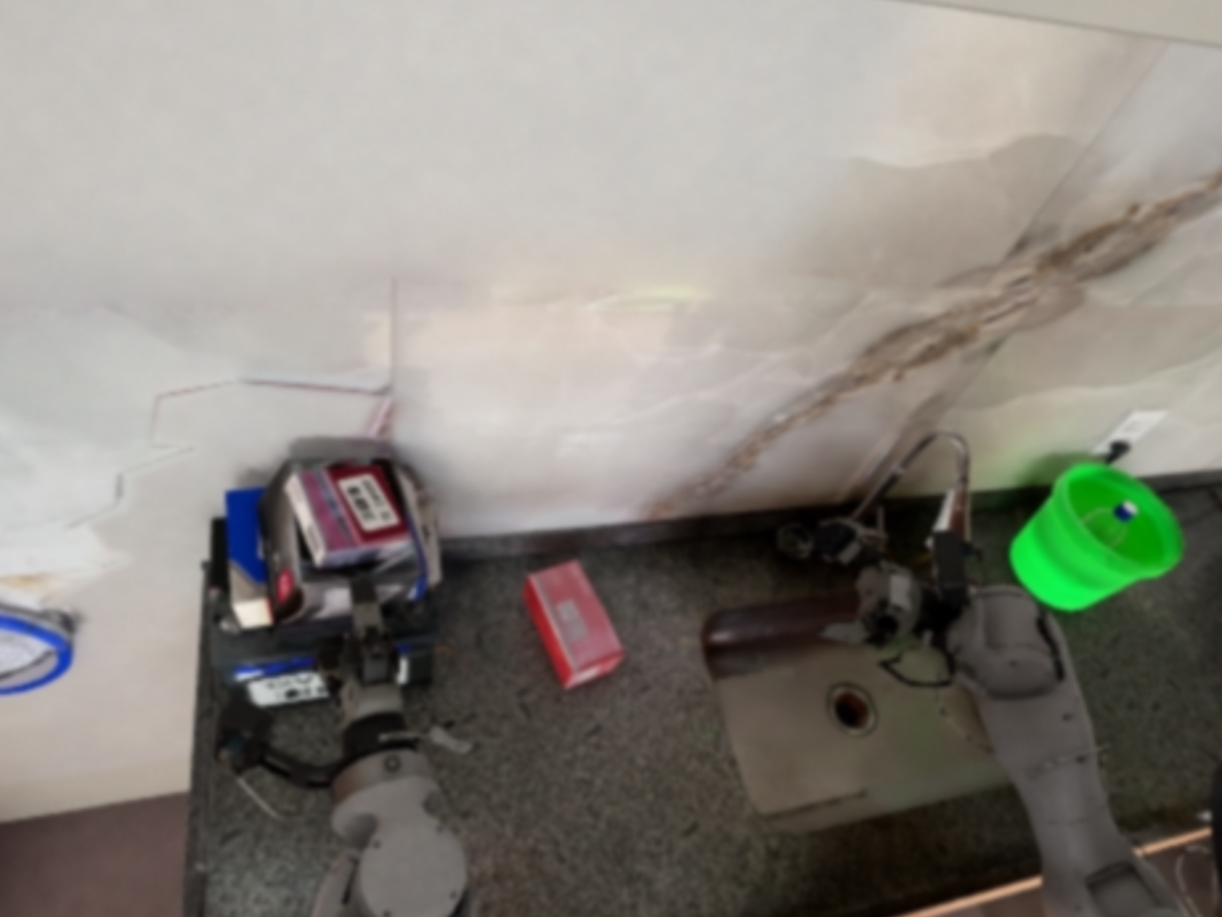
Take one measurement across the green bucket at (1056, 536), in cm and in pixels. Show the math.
Physical size ≈ 23.8 cm
Opposite edges: (1040, 598), (1150, 489)
Apparent size = √((1150 - 1040)² + (598 - 489)²) = 155 px
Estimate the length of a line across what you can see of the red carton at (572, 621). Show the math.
Physical size ≈ 14.9 cm
Opposite edges: (548, 567), (597, 675)
Apparent size = √((597 - 548)² + (675 - 567)²) = 119 px
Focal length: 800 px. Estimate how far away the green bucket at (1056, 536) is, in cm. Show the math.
Depth = focal length × physical size / apparent size = 800 × 23.8 / 155 = 122.8 cm
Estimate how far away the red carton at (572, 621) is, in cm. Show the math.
Depth = focal length × physical size / apparent size = 800 × 14.9 / 119 = 100.2 cm
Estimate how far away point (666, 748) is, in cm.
99.9
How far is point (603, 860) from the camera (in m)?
0.903
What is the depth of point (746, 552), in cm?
121.5
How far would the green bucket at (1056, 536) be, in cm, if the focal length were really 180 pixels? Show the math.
Depth = focal length × physical size / apparent size = 180 × 23.8 / 155 = 27.6 cm
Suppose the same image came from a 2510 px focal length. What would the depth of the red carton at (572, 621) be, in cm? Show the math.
Depth = focal length × physical size / apparent size = 2510 × 14.9 / 119 = 314.3 cm
